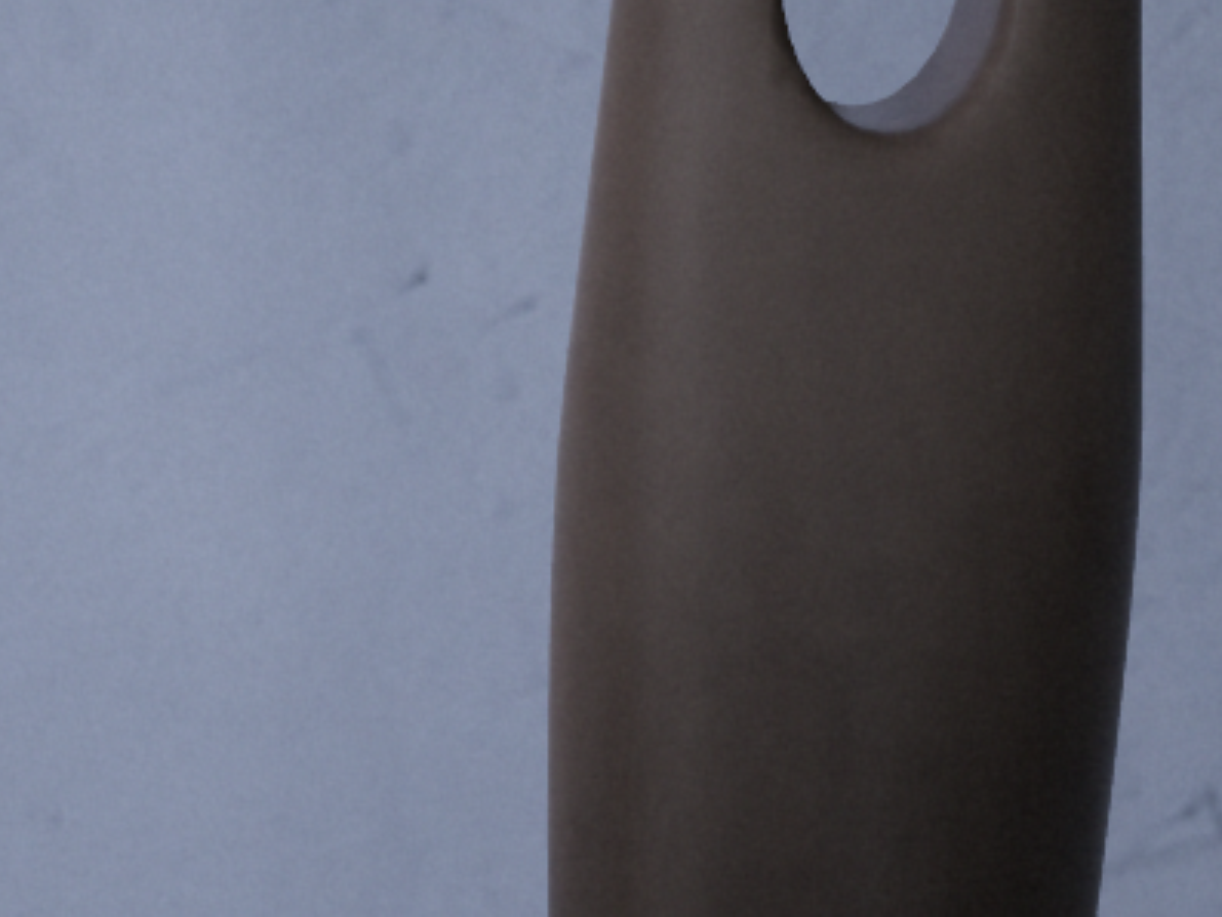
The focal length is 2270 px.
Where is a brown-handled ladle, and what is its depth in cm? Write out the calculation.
Pixel: (946, 493)
Endpoints: (567, 363), (1141, 363)
Apparent size = 1141 - 567 = 574 px
Real size ≈ 2.3 cm
Distance from the camera = focal length * real size / apparent size = 2270 * 2.3 / 574 = 9.1 cm
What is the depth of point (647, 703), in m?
0.089
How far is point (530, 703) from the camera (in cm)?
22.3
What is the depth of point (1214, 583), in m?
0.205
